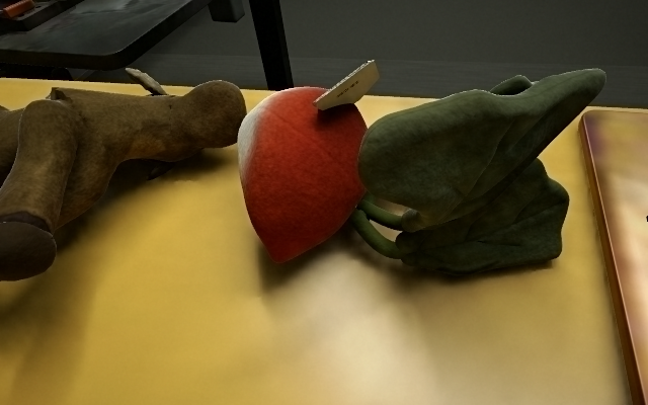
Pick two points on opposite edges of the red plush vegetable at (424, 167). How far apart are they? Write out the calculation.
Real size ≈ 13.0 cm
Opposite edges: (238, 160), (546, 172)
Size in pixels = √((546 − 238)² + (172 − 160)²) = 308 px
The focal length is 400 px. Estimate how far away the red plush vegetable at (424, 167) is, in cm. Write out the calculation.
Depth = focal length × real size ÷ size in pixels = 400 × 13.0 ÷ 308 = 16.9 cm
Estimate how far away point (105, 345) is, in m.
0.193
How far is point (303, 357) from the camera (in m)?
0.179
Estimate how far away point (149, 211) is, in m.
0.253
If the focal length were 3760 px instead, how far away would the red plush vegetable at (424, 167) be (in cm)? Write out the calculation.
Depth = focal length × real size ÷ size in pixels = 3760 × 13.0 ÷ 308 = 158.7 cm
